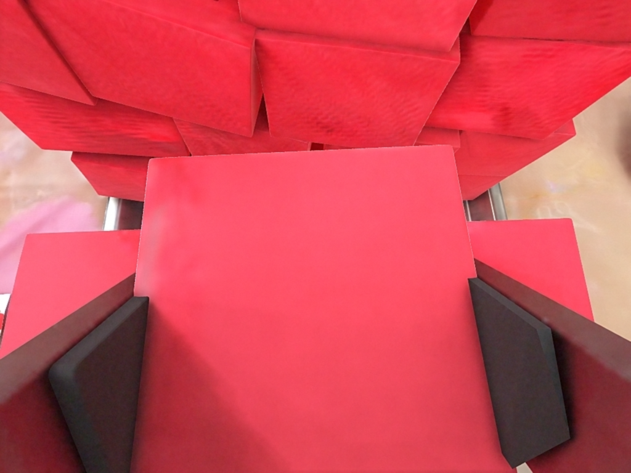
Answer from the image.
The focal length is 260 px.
Question: Assess if the red box @ x=313, y=103 is at a larger distance from the camera than the surface at x=606, y=316. Yes or no?
Answer: No

Question: Assess if the surface at x=6, y=22 is at a larger distance from the camera than the surface at x=113, y=327. Yes or no?
Answer: Yes

Question: Assess if the surface at x=125, y=121 is at a larger distance from the camera than the surface at x=523, y=79. Yes or no?
Answer: Yes

Question: What's the depth to the surface at x=148, y=74?
Answer: 3.7 in or so.

